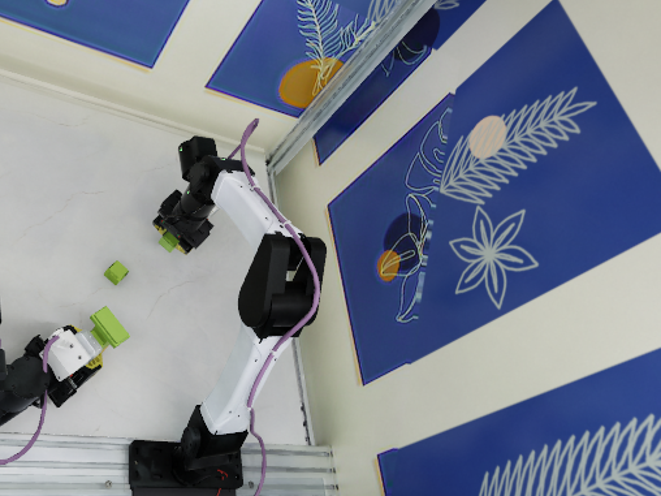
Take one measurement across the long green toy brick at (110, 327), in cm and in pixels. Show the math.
Physical span ≈ 6.4 cm
Endpoints: (97, 311), (122, 342)
Span in pixels = √((122 − 97)² + (342 − 311)²) = 40 px
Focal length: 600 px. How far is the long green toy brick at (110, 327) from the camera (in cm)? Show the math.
Distance = focal length × physical span ÷ span in pixels = 600 × 6.4 ÷ 40 = 96.0 cm
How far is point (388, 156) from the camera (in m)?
1.200
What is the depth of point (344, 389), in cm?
117.5
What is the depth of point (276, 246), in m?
0.762
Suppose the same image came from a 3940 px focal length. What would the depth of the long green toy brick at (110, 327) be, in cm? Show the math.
Distance = focal length × physical span ÷ span in pixels = 3940 × 6.4 ÷ 40 = 630.4 cm
